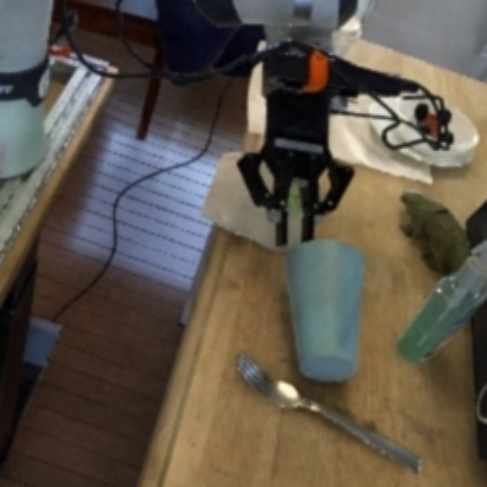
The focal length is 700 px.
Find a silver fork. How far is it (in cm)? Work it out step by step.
Pixel: (284, 394)
Edges: (236, 364), (418, 471)
Span in pixels = sqrt((418 - 236)^2 + (471 - 364)^2) = 211 px
Real span: about 19.9 cm
Depth = focal length * real span / span in pixels = 700 * 19.9 / 211 = 66.0 cm
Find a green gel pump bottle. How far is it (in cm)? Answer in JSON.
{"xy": [433, 337], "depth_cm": 73.9}
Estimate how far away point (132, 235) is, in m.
2.044
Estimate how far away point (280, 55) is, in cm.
72.2
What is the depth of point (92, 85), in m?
1.011
